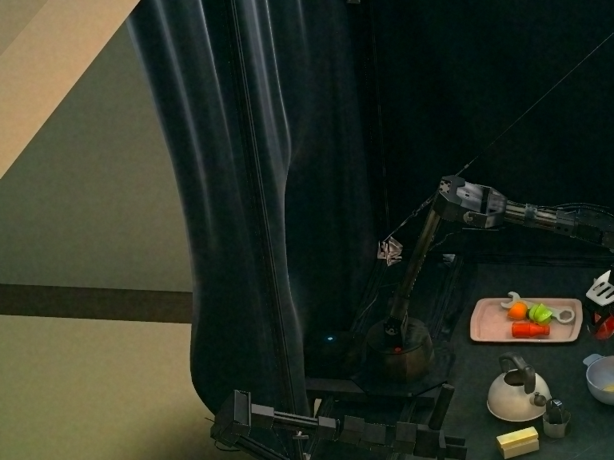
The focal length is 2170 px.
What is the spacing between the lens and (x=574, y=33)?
4315mm

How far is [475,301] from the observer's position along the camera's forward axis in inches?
178.41

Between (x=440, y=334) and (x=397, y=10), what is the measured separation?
26.23 inches

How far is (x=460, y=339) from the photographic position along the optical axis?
4426 millimetres

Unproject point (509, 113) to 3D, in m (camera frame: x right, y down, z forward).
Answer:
(0.415, -0.240, 4.453)

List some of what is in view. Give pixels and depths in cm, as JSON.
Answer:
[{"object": "green toy food", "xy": [540, 319], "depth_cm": 440.8}, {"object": "small round container", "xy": [553, 430], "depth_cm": 411.1}, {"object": "toy block", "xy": [524, 446], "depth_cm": 408.2}, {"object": "domed kitchenware", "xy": [531, 394], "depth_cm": 414.8}, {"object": "toy bottle", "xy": [516, 331], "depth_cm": 438.9}]

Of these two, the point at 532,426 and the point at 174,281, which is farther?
the point at 174,281

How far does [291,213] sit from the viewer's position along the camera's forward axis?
169.23 inches

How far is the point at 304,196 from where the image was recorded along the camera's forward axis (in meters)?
4.304

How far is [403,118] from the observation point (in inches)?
178.07

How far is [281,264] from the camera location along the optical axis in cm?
396.1

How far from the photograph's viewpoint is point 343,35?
14.265 feet

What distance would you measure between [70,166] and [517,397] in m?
1.970

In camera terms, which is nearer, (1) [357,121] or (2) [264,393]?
(2) [264,393]

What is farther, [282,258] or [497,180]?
[497,180]

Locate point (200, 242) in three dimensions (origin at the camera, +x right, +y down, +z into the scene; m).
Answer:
(-0.180, 0.021, 3.656)

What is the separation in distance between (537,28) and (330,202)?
21.25 inches

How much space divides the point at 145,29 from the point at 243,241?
0.597 meters
